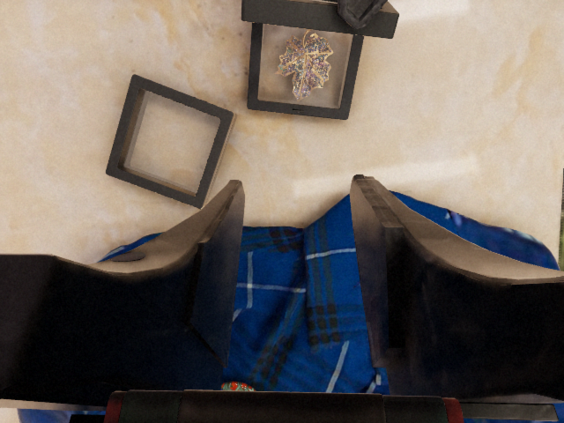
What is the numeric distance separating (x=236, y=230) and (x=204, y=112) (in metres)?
0.14

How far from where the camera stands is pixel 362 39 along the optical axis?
0.23 meters

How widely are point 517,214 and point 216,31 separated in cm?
25.6

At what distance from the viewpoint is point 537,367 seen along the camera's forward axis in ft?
0.15

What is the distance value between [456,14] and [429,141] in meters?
0.09

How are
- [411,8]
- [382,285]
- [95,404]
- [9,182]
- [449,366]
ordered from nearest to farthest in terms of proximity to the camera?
[95,404], [449,366], [382,285], [411,8], [9,182]

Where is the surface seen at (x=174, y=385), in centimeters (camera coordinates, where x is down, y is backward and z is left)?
(3.5, -7.6, 2.2)

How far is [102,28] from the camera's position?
0.26m

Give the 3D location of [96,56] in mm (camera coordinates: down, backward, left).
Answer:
(-107, -260, 129)

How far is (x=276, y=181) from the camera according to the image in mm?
277

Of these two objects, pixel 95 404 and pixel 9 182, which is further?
pixel 9 182

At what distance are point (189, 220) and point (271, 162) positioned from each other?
17.6cm

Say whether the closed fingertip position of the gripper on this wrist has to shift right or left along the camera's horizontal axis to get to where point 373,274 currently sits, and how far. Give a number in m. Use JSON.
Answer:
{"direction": "right", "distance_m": 0.020}

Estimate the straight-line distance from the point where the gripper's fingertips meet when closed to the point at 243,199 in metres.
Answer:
0.03

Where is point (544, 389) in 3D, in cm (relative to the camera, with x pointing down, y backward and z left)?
(2.1, -4.4, -3.1)

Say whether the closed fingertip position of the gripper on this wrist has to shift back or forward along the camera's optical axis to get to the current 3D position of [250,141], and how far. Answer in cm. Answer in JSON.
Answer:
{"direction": "forward", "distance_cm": 12.8}

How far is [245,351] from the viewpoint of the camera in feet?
0.91

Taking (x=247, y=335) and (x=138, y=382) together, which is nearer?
(x=138, y=382)

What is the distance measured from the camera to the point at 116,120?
0.883 feet

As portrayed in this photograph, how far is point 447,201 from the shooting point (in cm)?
27.9

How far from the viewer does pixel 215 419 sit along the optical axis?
0.03 m

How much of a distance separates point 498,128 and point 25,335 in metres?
0.30

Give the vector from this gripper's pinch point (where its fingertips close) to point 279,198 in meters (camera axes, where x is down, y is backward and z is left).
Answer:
(0.005, -0.136, 0.009)

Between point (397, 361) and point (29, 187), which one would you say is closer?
point (397, 361)

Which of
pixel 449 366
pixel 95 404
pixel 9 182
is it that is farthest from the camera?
pixel 9 182

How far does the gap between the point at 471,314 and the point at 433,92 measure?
238mm

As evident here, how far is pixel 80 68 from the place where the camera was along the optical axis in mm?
262
